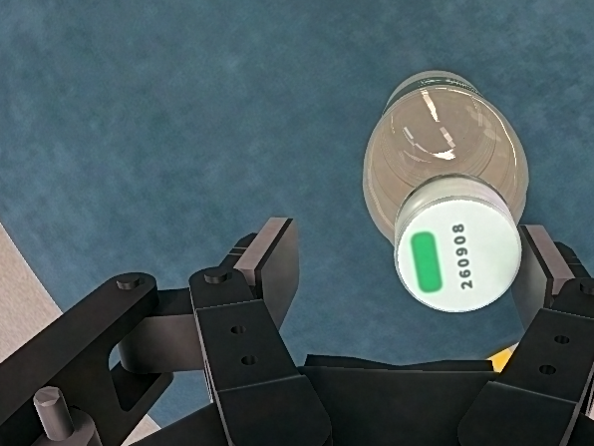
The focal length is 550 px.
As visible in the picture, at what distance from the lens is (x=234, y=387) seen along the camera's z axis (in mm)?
73

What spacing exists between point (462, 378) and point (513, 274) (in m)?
0.06

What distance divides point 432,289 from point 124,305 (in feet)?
0.25

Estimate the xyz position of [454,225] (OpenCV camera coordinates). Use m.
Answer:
(0.038, 0.001, 0.129)

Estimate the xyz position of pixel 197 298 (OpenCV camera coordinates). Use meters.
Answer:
(-0.020, 0.015, 0.108)

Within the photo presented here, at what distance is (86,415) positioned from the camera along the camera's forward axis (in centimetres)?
8.5

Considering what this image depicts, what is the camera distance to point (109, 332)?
9.8 cm

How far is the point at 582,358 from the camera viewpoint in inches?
2.81

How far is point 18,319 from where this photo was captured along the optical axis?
1.50m

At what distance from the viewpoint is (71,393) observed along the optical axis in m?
0.09

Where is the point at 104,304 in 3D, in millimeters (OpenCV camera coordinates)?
(-39, 17, 106)

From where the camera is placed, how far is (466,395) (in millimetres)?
77

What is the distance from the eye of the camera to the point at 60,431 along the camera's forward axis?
79 mm

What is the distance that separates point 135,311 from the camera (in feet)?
0.35
